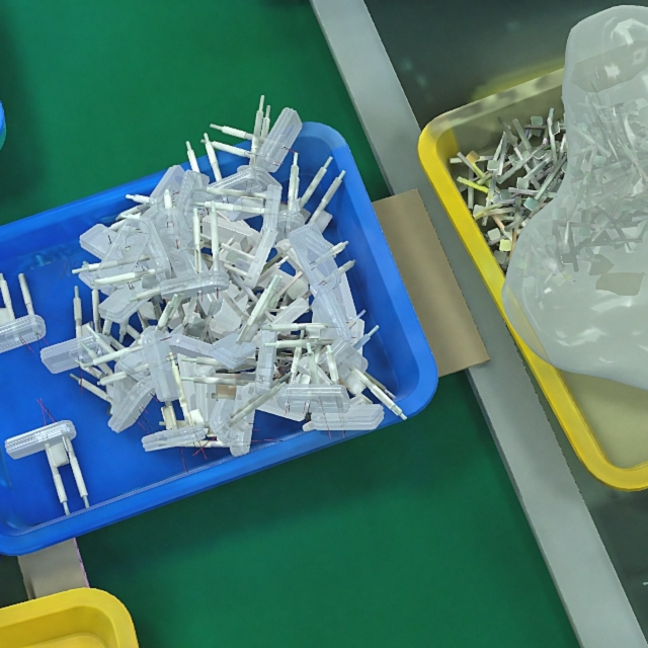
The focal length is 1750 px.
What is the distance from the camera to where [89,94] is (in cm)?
140.7

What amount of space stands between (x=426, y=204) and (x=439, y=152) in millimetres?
41

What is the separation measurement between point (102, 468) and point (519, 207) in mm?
361

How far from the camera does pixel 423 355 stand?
3.961ft

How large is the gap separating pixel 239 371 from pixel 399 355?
11.3 cm

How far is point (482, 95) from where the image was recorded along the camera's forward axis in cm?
138.4

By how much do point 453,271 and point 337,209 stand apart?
3.95 inches

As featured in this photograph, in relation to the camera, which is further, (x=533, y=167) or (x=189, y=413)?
(x=533, y=167)

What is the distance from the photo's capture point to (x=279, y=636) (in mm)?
1204

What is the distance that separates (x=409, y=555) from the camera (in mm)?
1228

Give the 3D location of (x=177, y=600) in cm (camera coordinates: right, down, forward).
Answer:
(-10.1, 19.2, 121.7)

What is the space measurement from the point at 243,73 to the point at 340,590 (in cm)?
44.1

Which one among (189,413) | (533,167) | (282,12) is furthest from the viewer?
(282,12)

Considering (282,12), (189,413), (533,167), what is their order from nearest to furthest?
(189,413) → (533,167) → (282,12)

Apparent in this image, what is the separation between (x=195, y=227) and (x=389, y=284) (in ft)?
0.468

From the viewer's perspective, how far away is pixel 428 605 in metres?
1.211

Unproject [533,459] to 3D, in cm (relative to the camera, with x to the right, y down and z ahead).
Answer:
(14.8, 9.6, 124.4)

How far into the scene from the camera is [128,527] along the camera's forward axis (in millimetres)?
1242

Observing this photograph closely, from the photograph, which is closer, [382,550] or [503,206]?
[382,550]

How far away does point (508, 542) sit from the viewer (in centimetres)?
123.1

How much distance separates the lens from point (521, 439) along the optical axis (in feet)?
4.105

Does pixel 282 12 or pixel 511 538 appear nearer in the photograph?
pixel 511 538

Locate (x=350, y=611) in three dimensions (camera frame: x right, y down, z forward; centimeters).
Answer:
(1.9, 19.8, 121.1)
